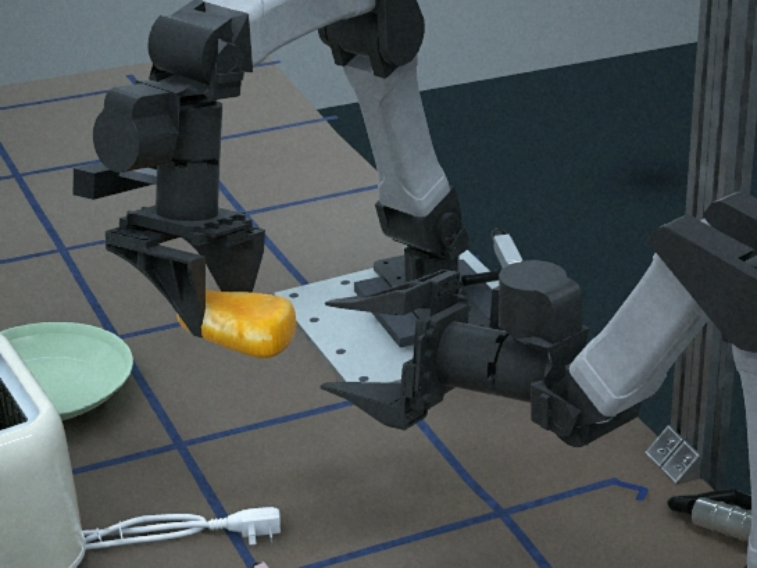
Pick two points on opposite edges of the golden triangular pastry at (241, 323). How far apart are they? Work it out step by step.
True size ≈ 8.3 cm
Edges: (204, 319), (295, 329)
Size in the image = √((295 - 204)² + (329 - 319)²) = 92 px
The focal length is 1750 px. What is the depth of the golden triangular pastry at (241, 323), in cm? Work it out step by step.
Depth = focal length · true size / size in the image = 1750 · 8.3 / 92 = 157.9 cm
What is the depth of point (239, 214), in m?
1.616
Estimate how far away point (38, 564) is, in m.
1.553
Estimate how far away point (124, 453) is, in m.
1.772
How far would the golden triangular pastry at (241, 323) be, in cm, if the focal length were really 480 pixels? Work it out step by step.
Depth = focal length · true size / size in the image = 480 · 8.3 / 92 = 43.3 cm
